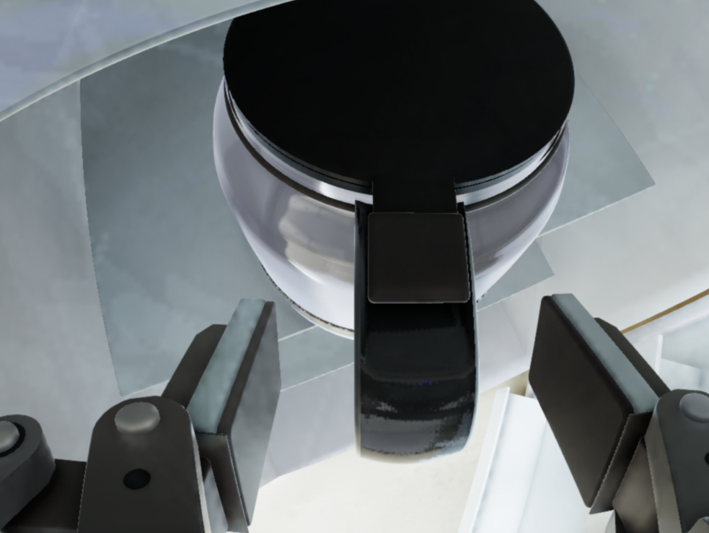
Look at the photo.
(1) Pixel 110,149 from the glass coffee pot near 444,94, distance, in cm?
Solution: 28.5 centimeters.
(2) Given pixel 286,363 and pixel 451,92, return the one closer to the camera.
Solution: Pixel 451,92.
(3) How far off is pixel 650,352 from pixel 389,299, in cm?
Solution: 23.5 centimeters.
(4) Distance, pixel 451,92 to pixel 286,363, in cm?
Solution: 39.0 centimeters.
(5) What distance separates the glass coffee pot near 444,94 from the camera, in cm?
Solution: 12.2 centimeters.
(6) What's the camera's distance to pixel 650,352, in cm?
Solution: 24.5 centimeters.
(7) Report the depth value at pixel 389,299. (Unit: cm)
Solution: 10.3 centimeters.
(8) Which is closer: pixel 110,149, pixel 325,502?
Solution: Pixel 110,149.
